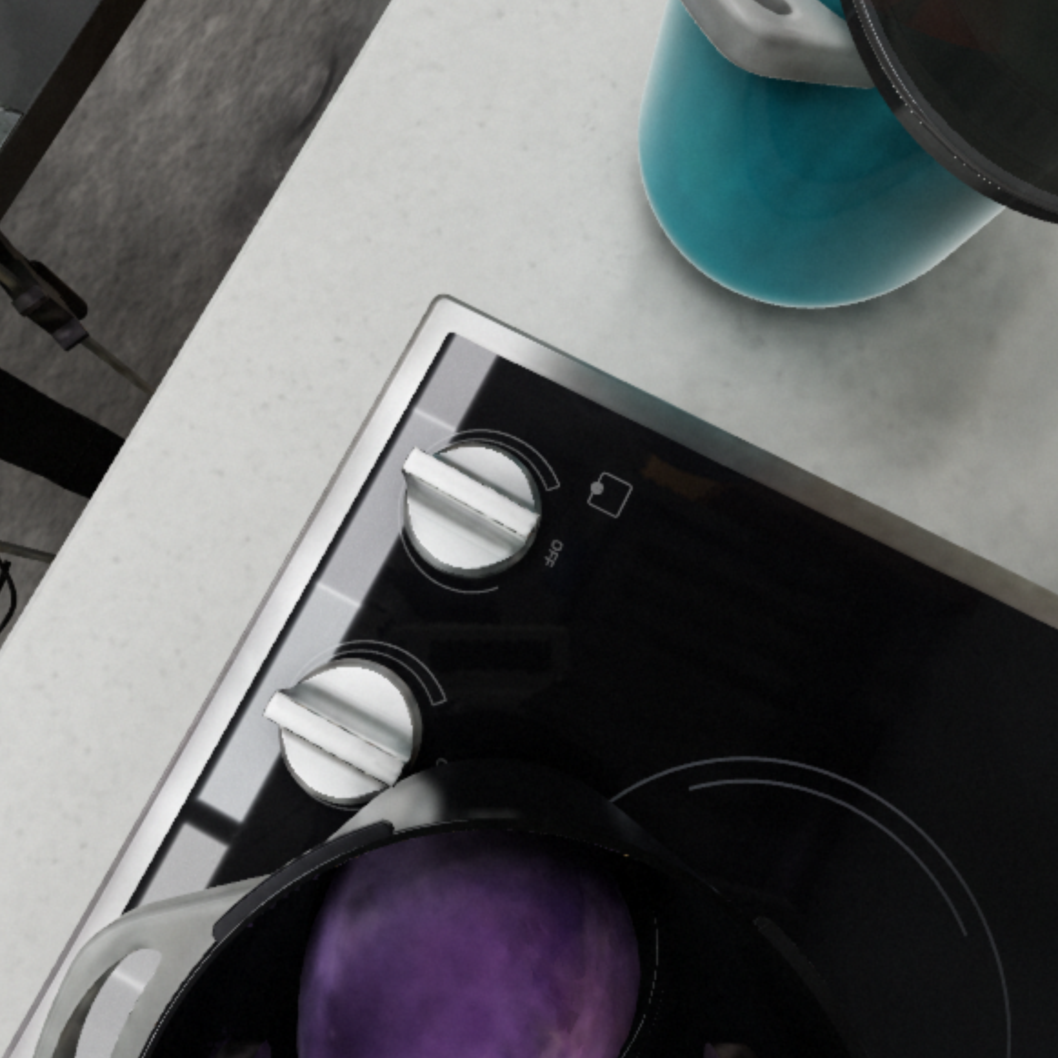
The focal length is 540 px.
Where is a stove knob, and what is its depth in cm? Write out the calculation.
Pixel: (480, 509)
Edge pixels: (403, 512), (541, 507)
Size in pixels = sqrt((541 - 403)^2 + (512 - 507)^2) = 138 px
Actual size ≈ 4.1 cm
Depth = focal length * actual size / size in pixels = 540 * 4.1 / 138 = 16.0 cm
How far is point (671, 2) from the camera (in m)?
0.14
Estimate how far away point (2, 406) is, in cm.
48.3
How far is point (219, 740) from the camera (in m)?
0.16
